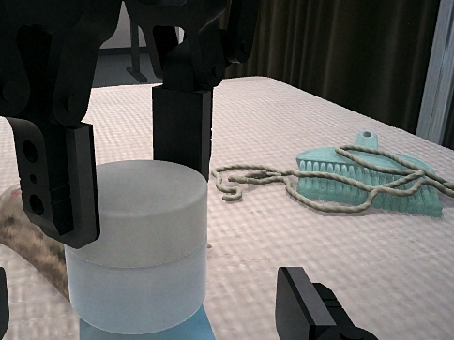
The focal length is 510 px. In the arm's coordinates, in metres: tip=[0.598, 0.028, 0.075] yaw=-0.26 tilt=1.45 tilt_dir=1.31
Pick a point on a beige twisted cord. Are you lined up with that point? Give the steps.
Beige twisted cord: at (416, 174)
Spot straight below the gripper: (144, 310)
Error right in the image ≈ 0.208 m
Error up in the image ≈ 0.243 m
Image right, in the arm's axes = (cos(yaw), sin(yaw)) = (cos(-0.26), sin(-0.26)) = (0.966, -0.257)
Image up, in the arm's axes = (-sin(yaw), cos(yaw)) = (0.257, 0.966)
Move = error right × image right + error up × image up = 0.208 × (0.966, -0.257) + 0.243 × (0.257, 0.966) = (0.263, 0.181) m
Target = tip + move = (0.598, 0.028) + (0.263, 0.181) = (0.861, 0.209) m
Length of the move = √(0.263² + 0.181²) = 0.319 m
Lined up (within 0.02 m)? 0.319 ≥ 0.02, so no
